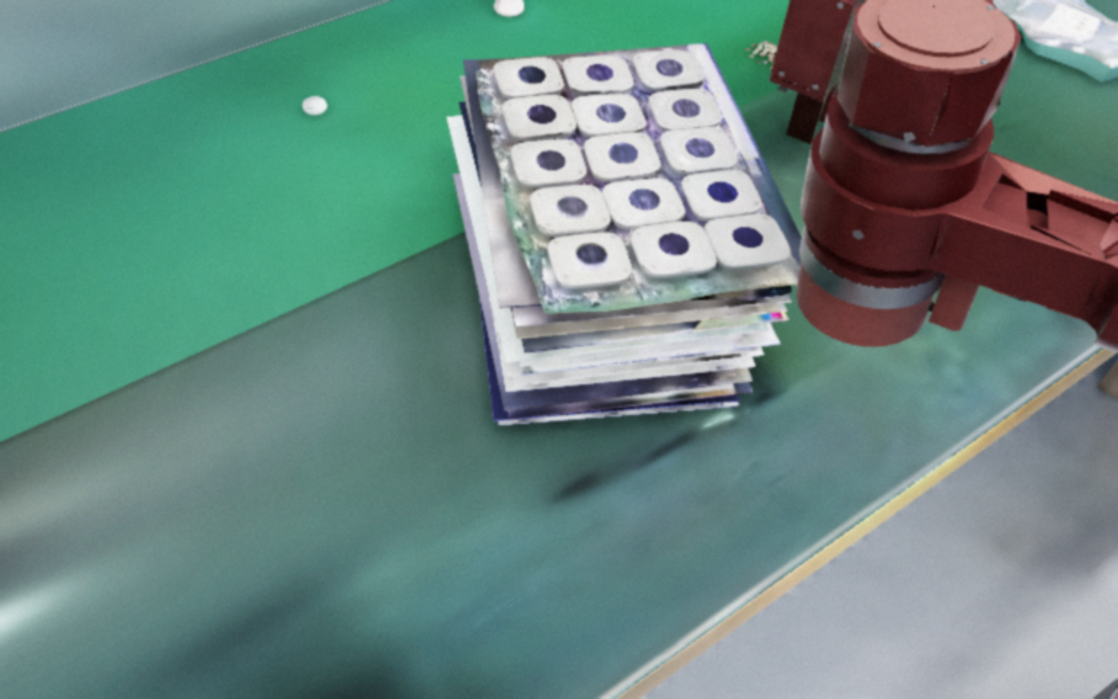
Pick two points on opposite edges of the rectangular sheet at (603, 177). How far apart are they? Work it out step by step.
True size ≈ 16.9 cm
Endpoints: (503, 191), (761, 155)
Apparent size = √((761 − 503)² + (191 − 155)²) = 260 px
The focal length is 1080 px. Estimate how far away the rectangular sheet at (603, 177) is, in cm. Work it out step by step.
Distance from the camera = focal length × true size ÷ apparent size = 1080 × 16.9 ÷ 260 = 70.2 cm
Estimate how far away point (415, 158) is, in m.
0.881
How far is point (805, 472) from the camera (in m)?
0.714
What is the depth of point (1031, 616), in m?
1.527
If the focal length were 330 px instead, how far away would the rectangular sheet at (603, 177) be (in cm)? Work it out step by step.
Distance from the camera = focal length × true size ÷ apparent size = 330 × 16.9 ÷ 260 = 21.4 cm
